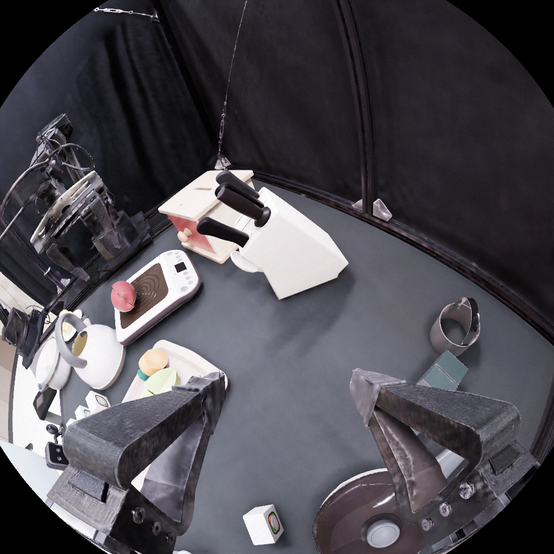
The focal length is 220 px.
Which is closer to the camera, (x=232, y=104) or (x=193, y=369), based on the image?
(x=193, y=369)

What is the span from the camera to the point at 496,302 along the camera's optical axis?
0.206m

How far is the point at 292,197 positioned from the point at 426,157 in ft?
1.017

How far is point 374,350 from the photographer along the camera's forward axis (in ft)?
0.760

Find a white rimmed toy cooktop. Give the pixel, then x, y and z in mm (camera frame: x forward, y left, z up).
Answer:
[171, 284], at (346, 177, -12)

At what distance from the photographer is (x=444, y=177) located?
0.214 metres

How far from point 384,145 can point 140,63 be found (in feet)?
2.383

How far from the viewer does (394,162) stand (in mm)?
266

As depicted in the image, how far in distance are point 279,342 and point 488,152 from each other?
1.136 ft

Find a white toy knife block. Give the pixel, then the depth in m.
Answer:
(300, 266), 0.271 m

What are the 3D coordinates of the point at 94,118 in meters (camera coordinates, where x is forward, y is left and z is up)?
(0.403, 0.572, 0.495)

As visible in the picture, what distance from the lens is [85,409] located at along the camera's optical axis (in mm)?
228

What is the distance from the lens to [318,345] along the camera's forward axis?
25.5cm

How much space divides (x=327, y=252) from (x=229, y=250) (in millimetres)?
201

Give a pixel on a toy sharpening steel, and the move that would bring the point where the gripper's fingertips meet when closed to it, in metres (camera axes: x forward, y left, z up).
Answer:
[243,208], offset (0.098, 0.037, 0.115)

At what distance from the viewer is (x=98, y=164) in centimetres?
51.1

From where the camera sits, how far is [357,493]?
0.367 ft

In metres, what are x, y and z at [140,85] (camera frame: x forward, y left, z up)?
(0.404, 0.408, 0.574)

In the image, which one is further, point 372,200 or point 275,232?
point 372,200

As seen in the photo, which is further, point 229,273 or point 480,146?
point 229,273
